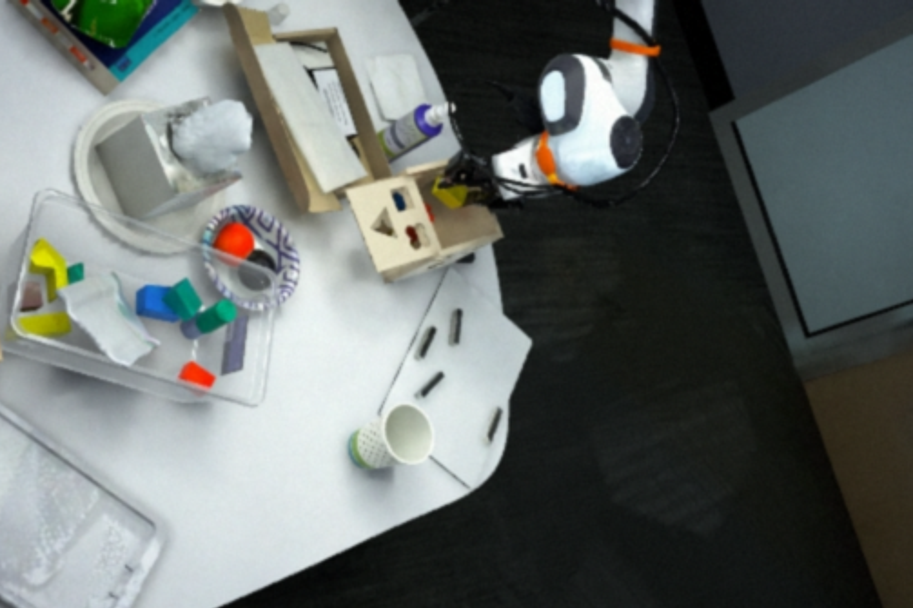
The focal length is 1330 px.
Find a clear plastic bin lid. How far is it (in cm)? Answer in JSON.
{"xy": [24, 545], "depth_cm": 157.0}
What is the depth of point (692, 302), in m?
3.810
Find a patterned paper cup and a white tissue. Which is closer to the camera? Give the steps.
Patterned paper cup: at (398, 443), depth ~ 193.4 cm
White tissue: at (204, 140), depth ~ 169.7 cm
Compare the depths: 169.7 < 193.4
Closer to the camera: white tissue
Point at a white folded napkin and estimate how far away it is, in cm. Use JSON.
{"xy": [385, 80], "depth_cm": 216.9}
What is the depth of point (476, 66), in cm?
348.0
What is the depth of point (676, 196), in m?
3.894
